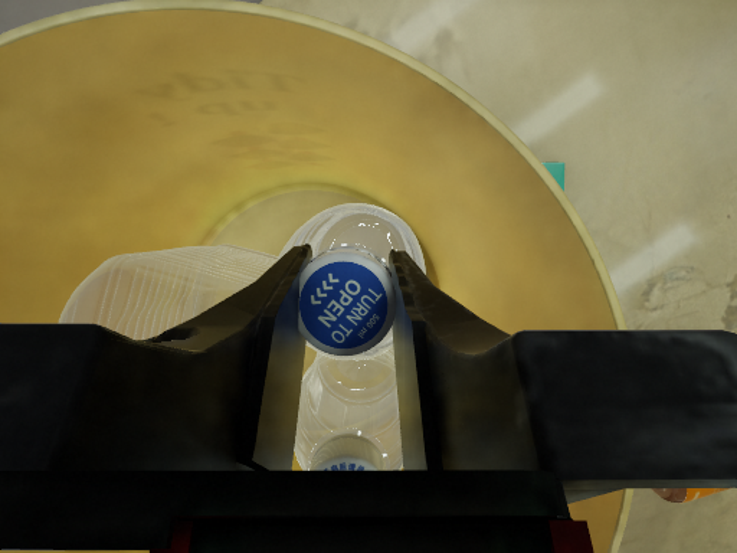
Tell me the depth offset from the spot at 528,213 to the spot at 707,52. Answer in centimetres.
Just about 20.9 centimetres.
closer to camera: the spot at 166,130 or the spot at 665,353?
The nearer one is the spot at 665,353.
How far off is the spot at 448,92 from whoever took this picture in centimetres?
I'd estimate 11.2 centimetres.
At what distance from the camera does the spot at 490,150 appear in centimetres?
Roughly 12.6 centimetres.
